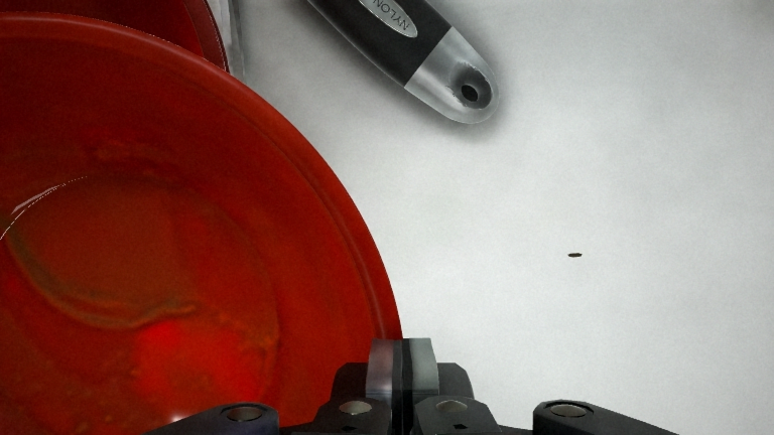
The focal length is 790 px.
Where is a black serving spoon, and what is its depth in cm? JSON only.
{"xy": [425, 37], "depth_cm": 28.4}
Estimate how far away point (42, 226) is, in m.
0.23
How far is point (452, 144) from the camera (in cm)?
31.2
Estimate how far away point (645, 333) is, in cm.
32.1
